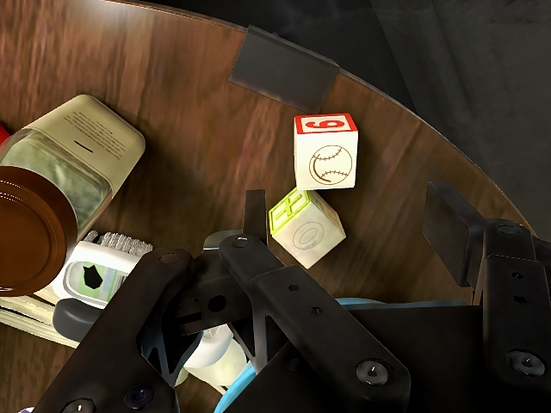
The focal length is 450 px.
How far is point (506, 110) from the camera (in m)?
0.927
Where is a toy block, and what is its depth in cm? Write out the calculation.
Pixel: (310, 237)
Edges: (281, 200), (329, 251)
Apparent size = sqrt((329 - 281)^2 + (251 - 200)^2) = 70 px
Real size ≈ 4.1 cm
Depth = focal length * real size / apparent size = 450 * 4.1 / 70 = 26.4 cm
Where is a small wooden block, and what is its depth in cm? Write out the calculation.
Pixel: (321, 164)
Edges: (326, 114), (326, 189)
Apparent size = 189 - 114 = 75 px
Real size ≈ 4.0 cm
Depth = focal length * real size / apparent size = 450 * 4.0 / 75 = 24.0 cm
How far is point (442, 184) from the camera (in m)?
0.161
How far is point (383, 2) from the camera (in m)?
1.015
